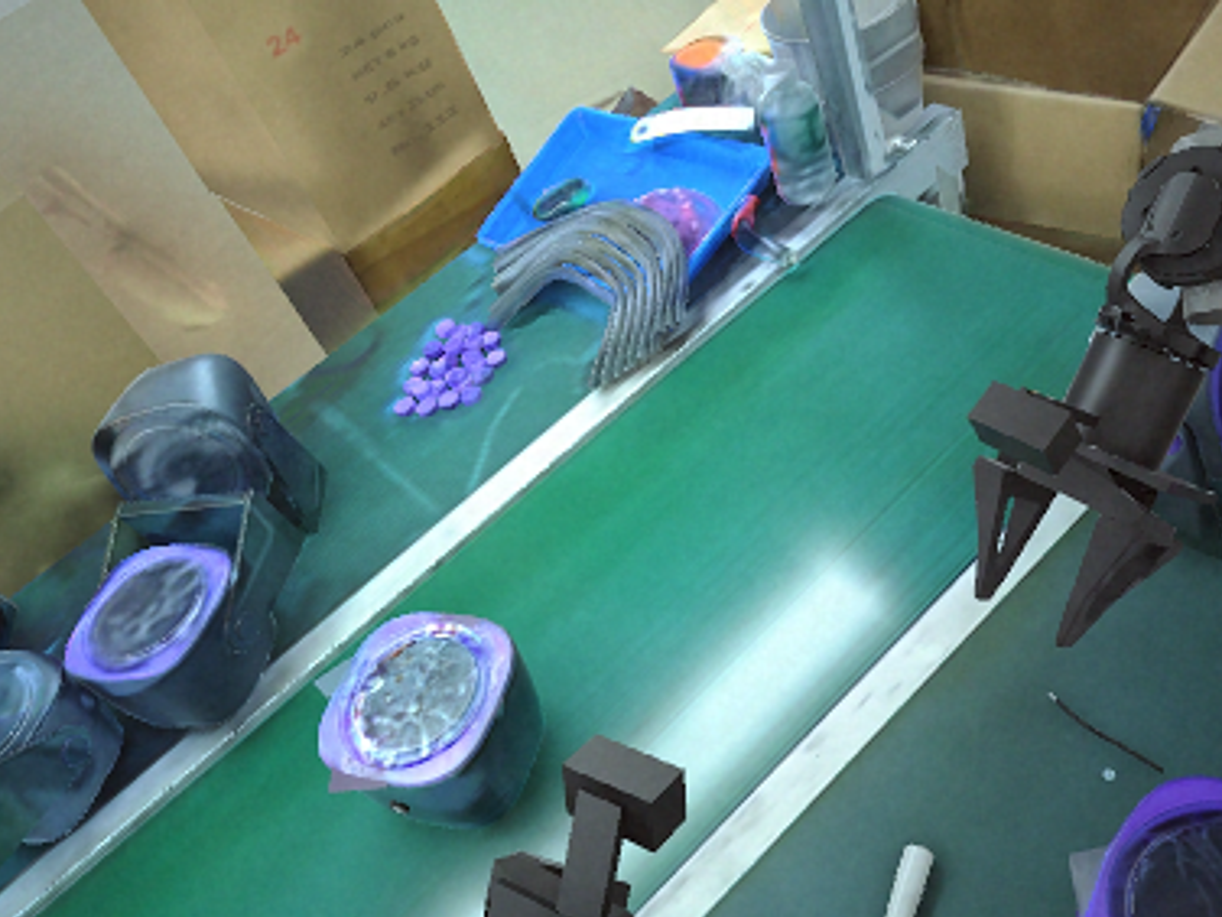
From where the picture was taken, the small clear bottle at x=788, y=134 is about 1.2 m away.
